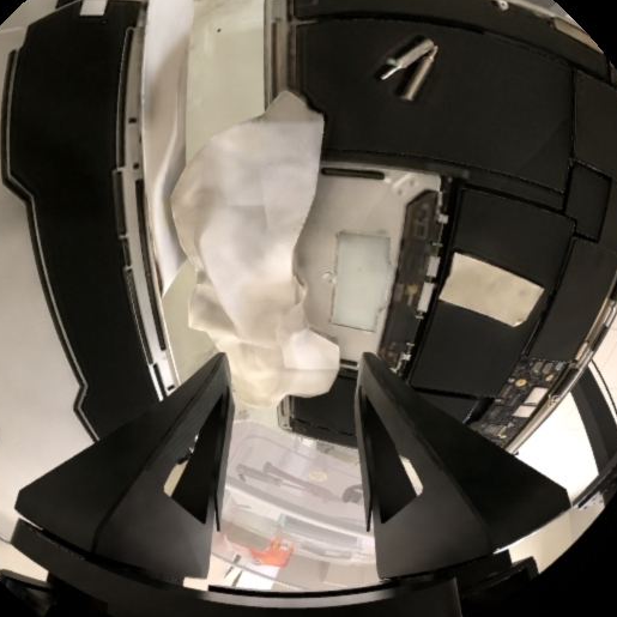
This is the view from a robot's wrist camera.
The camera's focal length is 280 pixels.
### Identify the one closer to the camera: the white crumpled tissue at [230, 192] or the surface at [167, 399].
surface at [167, 399]

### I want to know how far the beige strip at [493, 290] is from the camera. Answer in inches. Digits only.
4.4

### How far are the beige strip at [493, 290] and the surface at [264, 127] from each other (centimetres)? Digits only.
12.7

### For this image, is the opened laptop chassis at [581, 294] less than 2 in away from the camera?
No

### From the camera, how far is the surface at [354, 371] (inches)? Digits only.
6.5

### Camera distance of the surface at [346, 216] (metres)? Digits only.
0.119

